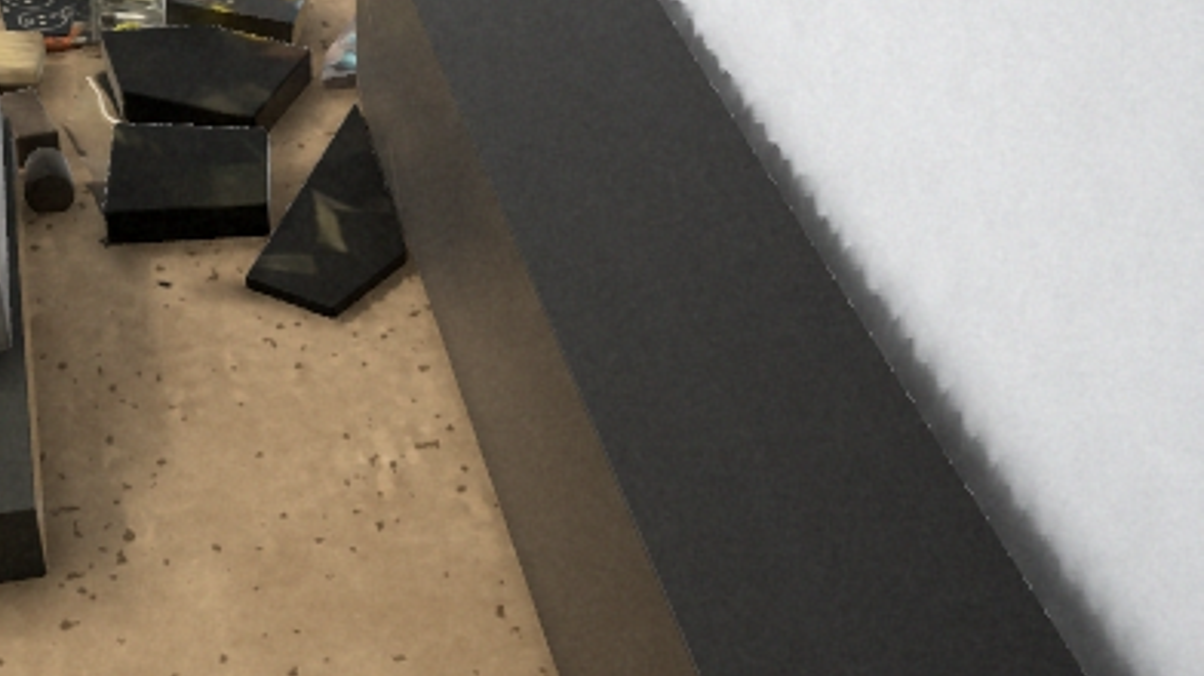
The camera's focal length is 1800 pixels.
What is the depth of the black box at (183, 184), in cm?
96.1
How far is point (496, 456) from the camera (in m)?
0.80
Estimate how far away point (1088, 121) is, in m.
0.57
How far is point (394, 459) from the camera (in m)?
0.83
